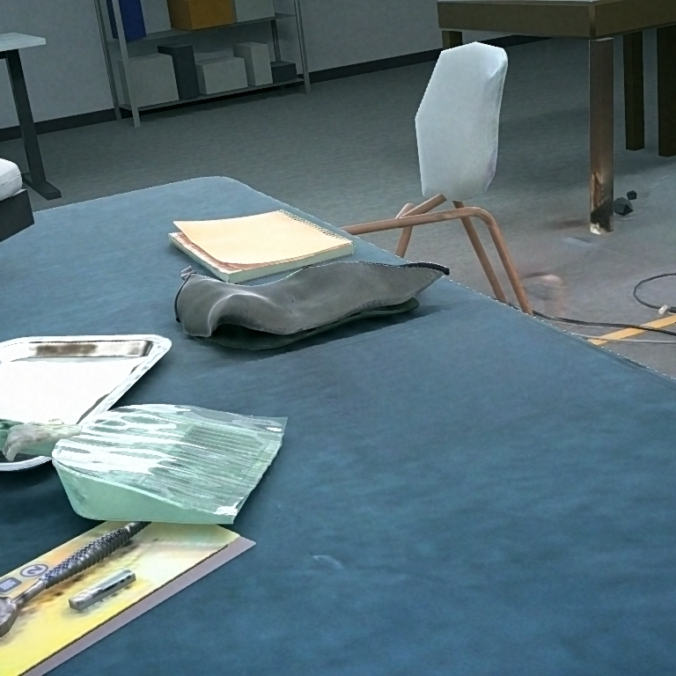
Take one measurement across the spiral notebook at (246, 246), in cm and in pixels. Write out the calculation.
True size ~ 18.7 cm
Endpoints: (184, 254), (343, 236)
Size in pixels = sqrt((343 - 184)**2 + (254 - 236)**2) = 160 px
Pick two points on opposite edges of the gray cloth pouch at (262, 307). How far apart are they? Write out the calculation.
True size ~ 23.3 cm
Endpoints: (174, 310), (419, 302)
Size in pixels = sqrt((419 - 174)**2 + (310 - 302)**2) = 245 px
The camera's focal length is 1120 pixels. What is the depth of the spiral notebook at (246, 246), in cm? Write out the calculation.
Depth = focal length * true size / size in pixels = 1120 * 18.7 / 160 = 130.9 cm
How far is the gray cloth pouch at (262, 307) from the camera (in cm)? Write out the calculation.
Depth = focal length * true size / size in pixels = 1120 * 23.3 / 245 = 106.5 cm
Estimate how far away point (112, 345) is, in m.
1.021
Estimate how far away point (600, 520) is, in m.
0.664
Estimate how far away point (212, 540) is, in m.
0.684
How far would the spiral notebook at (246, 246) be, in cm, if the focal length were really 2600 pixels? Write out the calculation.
Depth = focal length * true size / size in pixels = 2600 * 18.7 / 160 = 303.9 cm
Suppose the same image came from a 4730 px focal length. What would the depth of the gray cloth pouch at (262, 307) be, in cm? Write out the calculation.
Depth = focal length * true size / size in pixels = 4730 * 23.3 / 245 = 449.8 cm
